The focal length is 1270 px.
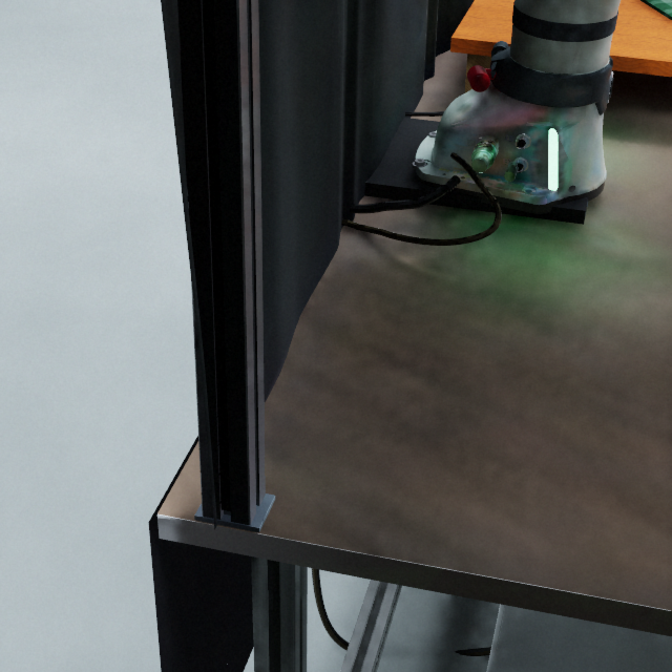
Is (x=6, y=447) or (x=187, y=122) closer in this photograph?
(x=187, y=122)

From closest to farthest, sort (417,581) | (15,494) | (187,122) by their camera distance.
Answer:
(187,122) → (417,581) → (15,494)

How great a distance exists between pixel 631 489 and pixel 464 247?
0.422m

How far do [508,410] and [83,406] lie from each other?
1364 millimetres

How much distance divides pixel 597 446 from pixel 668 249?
0.380 meters

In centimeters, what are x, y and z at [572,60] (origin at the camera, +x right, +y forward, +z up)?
(25.5, 136.9, 29.7)

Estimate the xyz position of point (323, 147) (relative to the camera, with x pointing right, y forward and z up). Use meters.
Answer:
(-0.012, 1.253, 0.186)

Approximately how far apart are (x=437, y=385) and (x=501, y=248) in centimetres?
27.7

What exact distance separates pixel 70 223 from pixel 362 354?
1884 millimetres

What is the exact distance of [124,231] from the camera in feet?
9.590

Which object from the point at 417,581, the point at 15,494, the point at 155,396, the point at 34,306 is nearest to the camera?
the point at 417,581

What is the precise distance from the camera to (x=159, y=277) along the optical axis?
274.8cm

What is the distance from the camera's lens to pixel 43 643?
1.854 metres

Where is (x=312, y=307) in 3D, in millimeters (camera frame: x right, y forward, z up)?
(-24, 1275, 29)

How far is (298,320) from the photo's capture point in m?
1.253

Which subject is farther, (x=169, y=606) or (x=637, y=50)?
(x=637, y=50)

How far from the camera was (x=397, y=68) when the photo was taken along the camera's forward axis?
155.2 cm

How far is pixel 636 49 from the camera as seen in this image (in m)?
1.656

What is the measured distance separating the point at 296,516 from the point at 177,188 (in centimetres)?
219.5

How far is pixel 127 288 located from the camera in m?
2.709

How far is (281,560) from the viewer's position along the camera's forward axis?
0.999 meters

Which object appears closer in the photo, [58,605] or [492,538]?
[492,538]

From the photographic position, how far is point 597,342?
122.8 centimetres
